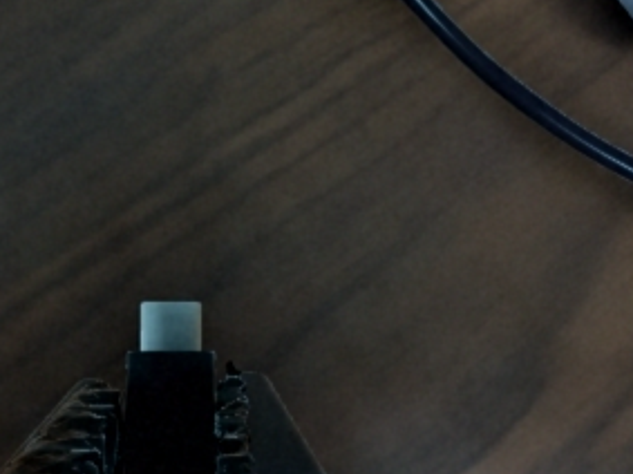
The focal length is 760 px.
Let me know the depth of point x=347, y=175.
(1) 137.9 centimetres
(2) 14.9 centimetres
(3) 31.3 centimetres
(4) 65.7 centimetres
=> 2
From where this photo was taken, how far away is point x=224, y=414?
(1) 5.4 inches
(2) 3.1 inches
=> 2
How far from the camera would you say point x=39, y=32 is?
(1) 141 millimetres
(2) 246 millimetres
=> 1
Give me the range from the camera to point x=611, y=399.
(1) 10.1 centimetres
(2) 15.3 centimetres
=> 2
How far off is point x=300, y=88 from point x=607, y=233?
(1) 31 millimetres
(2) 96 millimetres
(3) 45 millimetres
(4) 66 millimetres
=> 4
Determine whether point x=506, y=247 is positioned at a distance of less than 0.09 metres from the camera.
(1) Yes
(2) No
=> 2
